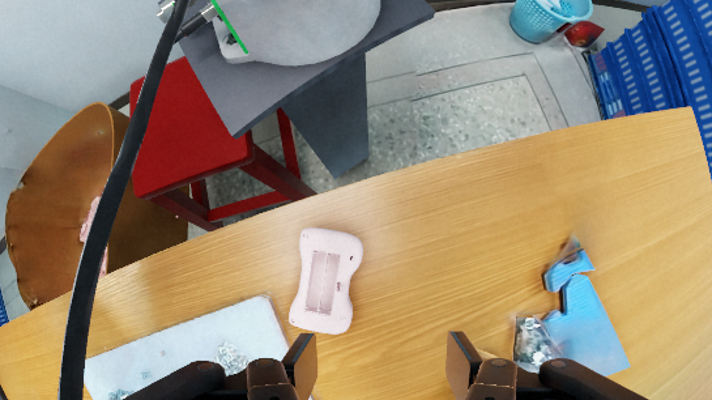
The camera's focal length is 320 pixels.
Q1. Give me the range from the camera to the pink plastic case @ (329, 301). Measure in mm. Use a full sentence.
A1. The pink plastic case @ (329, 301) appears at a camera distance of 264 mm.

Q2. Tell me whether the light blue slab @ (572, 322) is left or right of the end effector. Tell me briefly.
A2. The light blue slab @ (572, 322) lies to the gripper's right.

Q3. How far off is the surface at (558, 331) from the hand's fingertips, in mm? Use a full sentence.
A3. The gap from the gripper tips to the surface at (558, 331) is around 200 mm.

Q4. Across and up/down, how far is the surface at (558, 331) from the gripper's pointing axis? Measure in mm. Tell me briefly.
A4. The gripper should go 161 mm right and 38 mm down.

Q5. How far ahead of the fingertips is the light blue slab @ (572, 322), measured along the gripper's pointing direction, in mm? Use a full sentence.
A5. Along the gripper's pointing direction, the light blue slab @ (572, 322) lies ahead of the fingertips by 113 mm.

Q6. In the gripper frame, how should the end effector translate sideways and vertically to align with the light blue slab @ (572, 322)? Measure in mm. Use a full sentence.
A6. It's 177 mm right and 31 mm down in the gripper's frame.

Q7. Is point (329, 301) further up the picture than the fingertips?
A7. Yes.

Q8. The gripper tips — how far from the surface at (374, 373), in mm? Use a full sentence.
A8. The surface at (374, 373) is located 150 mm from the end effector's fingertips.

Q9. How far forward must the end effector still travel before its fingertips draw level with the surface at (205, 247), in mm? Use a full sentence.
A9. In the gripper's forward direction, the gap from the tips to the surface at (205, 247) measures 126 mm.

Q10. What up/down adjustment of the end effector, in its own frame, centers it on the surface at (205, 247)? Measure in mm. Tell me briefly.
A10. Move 38 mm up.

